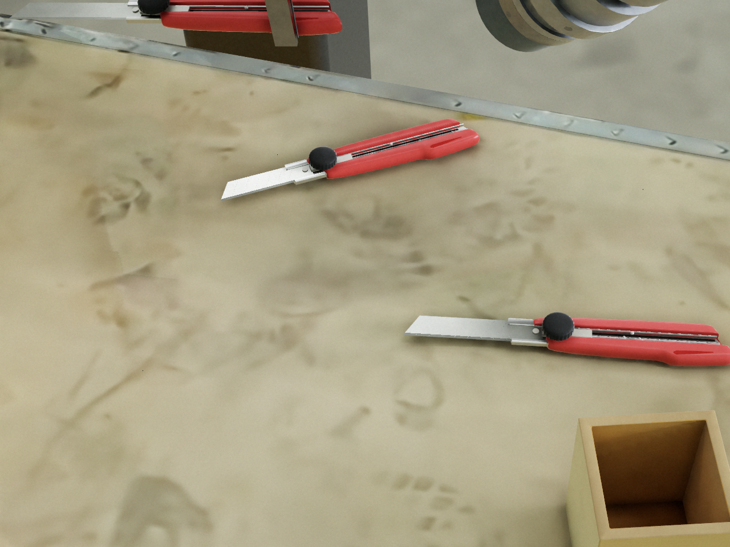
Checking: how far is the surface at column 454, row 514 from the red utility knife at pixel column 645, row 341? Use a full sentence. -> The actual distance between the surface at column 454, row 514 and the red utility knife at pixel column 645, row 341 is close to 18.5 centimeters.
Check the photo: how much farther is the surface at column 51, row 40 than the surface at column 673, row 284? Use a full sentence. -> Compared with the surface at column 673, row 284, the surface at column 51, row 40 is farther from the lens by 20.4 centimeters.
What depth would a depth sensor at the camera report for the surface at column 454, row 514? Use a full sentence. -> The estimated depth of the surface at column 454, row 514 from the camera is 83.6 centimeters.
If you measured from the camera, would the surface at column 226, row 78 or the red utility knife at pixel column 645, row 341 be closer? Use a full sentence. -> Of the red utility knife at pixel column 645, row 341 and the surface at column 226, row 78, the one nearer the lens is the red utility knife at pixel column 645, row 341.
Camera-to-surface at column 665, row 101 range? Use a full sentence. -> The surface at column 665, row 101 sits 212.4 centimeters from the camera.
